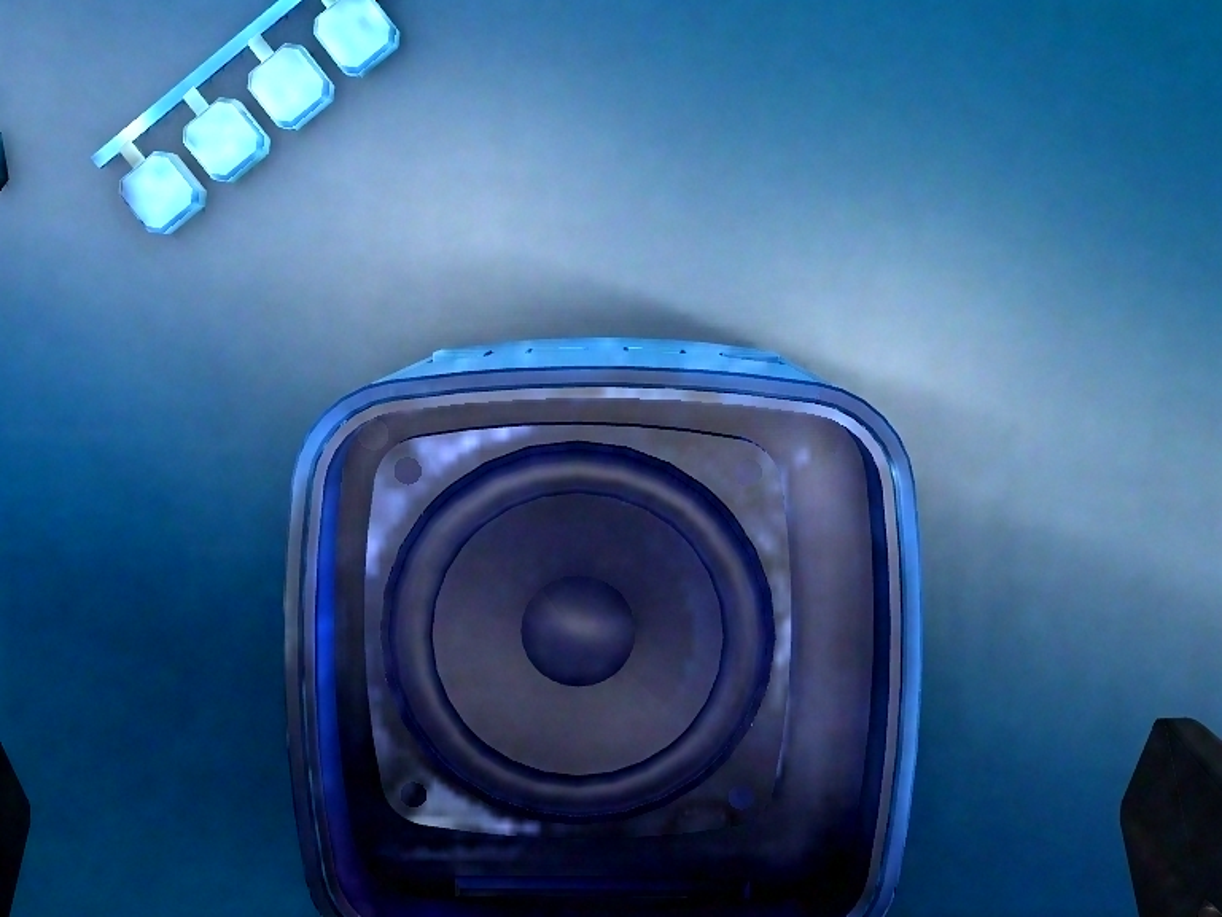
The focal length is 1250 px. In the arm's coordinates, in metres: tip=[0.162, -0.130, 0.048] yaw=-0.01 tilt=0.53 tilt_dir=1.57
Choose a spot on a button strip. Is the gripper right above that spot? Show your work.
Button strip: at (164, 196)
Going straight down, the gripper lands at: (586, 627)
Gap right in the image: about -0.067 m
Gap up in the image: about 0.054 m
Image right, in the arm's axes = (cos(yaw), sin(yaw)) = (cos(-0.01), sin(-0.01)) = (1.000, -0.010)
Image up, in the arm's axes = (-sin(yaw), cos(yaw)) = (0.010, 1.000)
Move = gap right * image right + gap up * image up = -0.067 * (1.000, -0.010) + 0.054 * (0.010, 1.000) = (-0.066, 0.055) m
New position = tip + move = (0.162, -0.130) + (-0.066, 0.055) = (0.096, -0.075) m
Length of the move = sqrt((-0.066)^2 + 0.055^2) = 0.086 m
Lined up (within 0.02 m)? 0.086 >= 0.02, so no
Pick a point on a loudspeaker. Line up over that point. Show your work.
Loudspeaker: at (495, 682)
Going straight down, the gripper lands at: (586, 627)
Gap right in the image: about -0.011 m
Gap up in the image: about -0.008 m
Image right, in the arm's axes = (cos(yaw), sin(yaw)) = (cos(-0.01), sin(-0.01)) = (1.000, -0.010)
Image up, in the arm's axes = (-sin(yaw), cos(yaw)) = (0.010, 1.000)
Move = gap right * image right + gap up * image up = -0.011 * (1.000, -0.010) + (-0.008) * (0.010, 1.000) = (-0.011, -0.008) m
New position = tip + move = (0.162, -0.130) + (-0.011, -0.008) = (0.151, -0.138) m
Length of the move = sqrt((-0.011)^2 + (-0.008)^2) = 0.014 m
Lined up already (within 0.02 m)? 0.014 < 0.02, so yes
